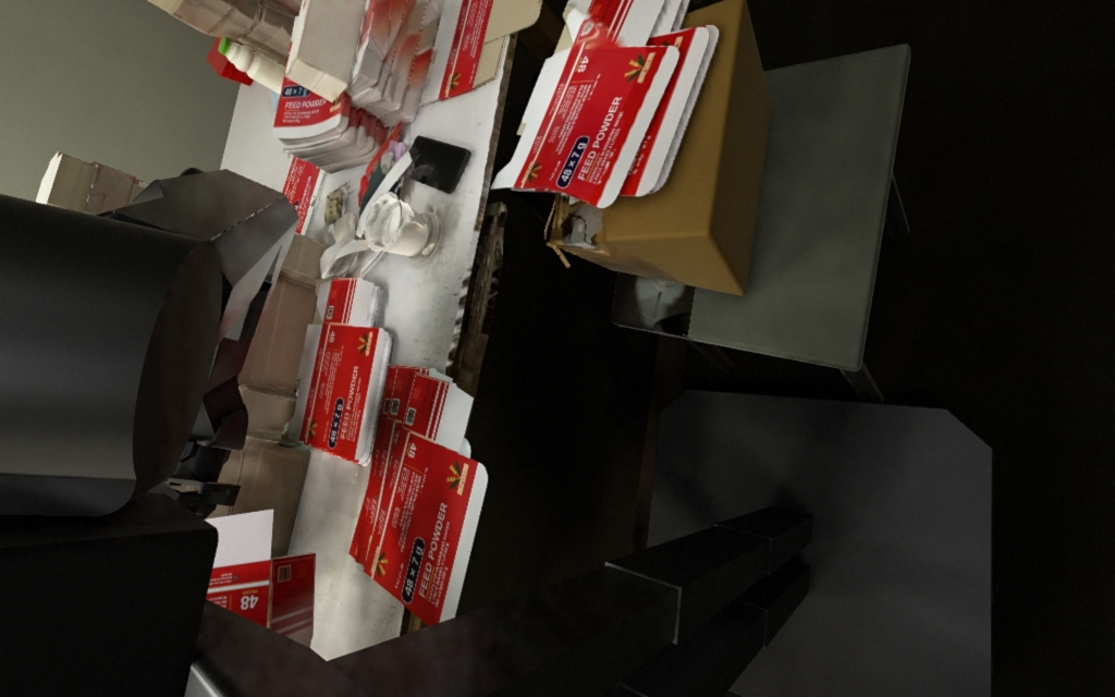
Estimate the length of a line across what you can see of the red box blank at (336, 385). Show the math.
Actual size ~ 31.2 cm
Edges: (324, 449), (357, 277)
Apparent size = sqrt((357 - 324)**2 + (449 - 277)**2) = 175 px
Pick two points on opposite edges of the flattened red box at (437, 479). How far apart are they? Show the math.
Actual size ~ 30.6 cm
Edges: (406, 606), (460, 388)
Apparent size = sqrt((460 - 406)**2 + (606 - 388)**2) = 225 px
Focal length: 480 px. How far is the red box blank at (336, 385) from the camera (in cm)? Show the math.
Distance = focal length * actual size / apparent size = 480 * 31.2 / 175 = 85.6 cm
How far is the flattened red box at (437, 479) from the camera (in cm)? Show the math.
Distance = focal length * actual size / apparent size = 480 * 30.6 / 225 = 65.3 cm
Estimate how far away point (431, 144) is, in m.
0.839
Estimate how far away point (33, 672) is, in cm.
16.6
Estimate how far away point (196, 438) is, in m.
0.657
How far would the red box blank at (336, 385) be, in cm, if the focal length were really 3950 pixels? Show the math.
Distance = focal length * actual size / apparent size = 3950 * 31.2 / 175 = 704.2 cm
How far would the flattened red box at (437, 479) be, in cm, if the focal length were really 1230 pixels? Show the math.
Distance = focal length * actual size / apparent size = 1230 * 30.6 / 225 = 167.3 cm
